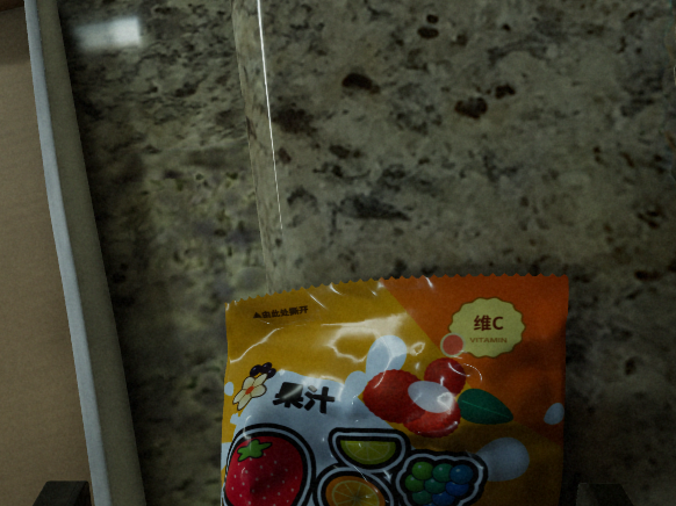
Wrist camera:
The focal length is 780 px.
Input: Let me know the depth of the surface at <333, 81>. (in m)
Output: 0.240 m or so.
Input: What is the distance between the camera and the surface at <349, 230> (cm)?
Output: Roughly 22.1 cm.
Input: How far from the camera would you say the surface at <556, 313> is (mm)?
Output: Depth: 186 mm.
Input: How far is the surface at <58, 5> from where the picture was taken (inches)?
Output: Around 15.7 in.
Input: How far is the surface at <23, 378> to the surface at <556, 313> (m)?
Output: Around 0.234 m, point to point.
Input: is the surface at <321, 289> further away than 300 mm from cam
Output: No
